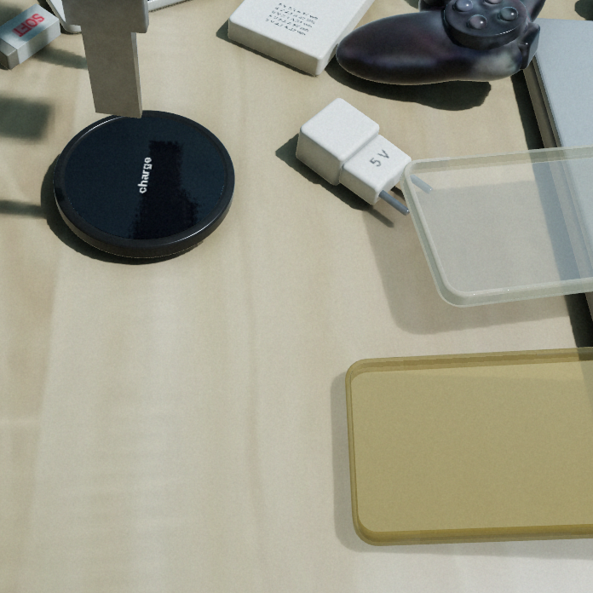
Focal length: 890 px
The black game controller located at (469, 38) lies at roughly 0.459 meters from the camera.
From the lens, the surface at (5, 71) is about 0.479 meters away.
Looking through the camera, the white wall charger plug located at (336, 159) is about 0.443 meters away.
